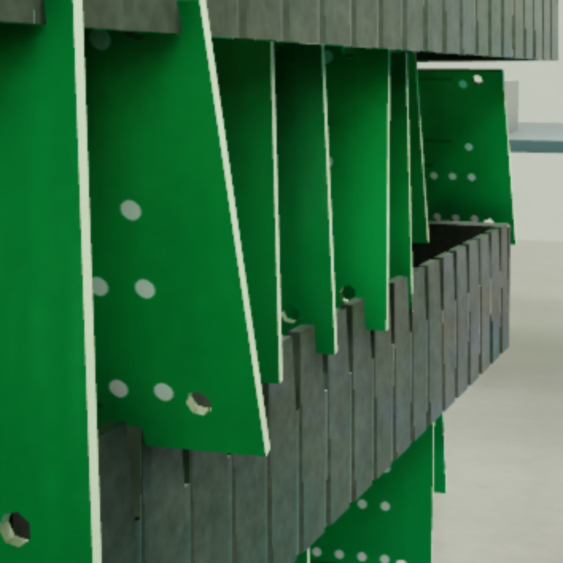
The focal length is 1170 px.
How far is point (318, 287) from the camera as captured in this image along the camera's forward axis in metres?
0.197

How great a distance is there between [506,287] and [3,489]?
0.251 m

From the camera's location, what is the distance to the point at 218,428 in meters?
0.144

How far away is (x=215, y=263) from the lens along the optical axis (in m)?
0.133

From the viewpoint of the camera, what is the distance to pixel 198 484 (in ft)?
0.534

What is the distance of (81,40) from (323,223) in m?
0.097

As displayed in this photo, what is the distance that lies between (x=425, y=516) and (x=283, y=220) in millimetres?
130

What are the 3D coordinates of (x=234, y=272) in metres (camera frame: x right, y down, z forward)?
(-0.005, -0.001, 0.133)

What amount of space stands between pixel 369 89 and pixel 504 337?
0.145 meters

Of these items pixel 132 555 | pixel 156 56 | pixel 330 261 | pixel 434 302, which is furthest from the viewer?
pixel 434 302

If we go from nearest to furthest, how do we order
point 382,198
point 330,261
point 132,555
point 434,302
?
point 132,555 → point 330,261 → point 382,198 → point 434,302

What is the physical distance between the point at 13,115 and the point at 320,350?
10.6cm

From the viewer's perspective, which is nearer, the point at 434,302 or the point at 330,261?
the point at 330,261

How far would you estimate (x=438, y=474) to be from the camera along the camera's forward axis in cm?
36.8

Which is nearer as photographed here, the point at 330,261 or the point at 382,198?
the point at 330,261

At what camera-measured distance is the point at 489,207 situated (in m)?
0.350

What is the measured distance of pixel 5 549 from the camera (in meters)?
0.111

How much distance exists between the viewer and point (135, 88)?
126mm

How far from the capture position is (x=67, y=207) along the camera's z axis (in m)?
0.102

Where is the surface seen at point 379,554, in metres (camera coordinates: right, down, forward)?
(0.025, 0.069, 0.305)

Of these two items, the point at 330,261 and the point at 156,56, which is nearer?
the point at 156,56

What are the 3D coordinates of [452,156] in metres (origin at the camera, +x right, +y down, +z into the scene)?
(0.051, -0.037, 0.346)

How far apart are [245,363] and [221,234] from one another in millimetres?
17
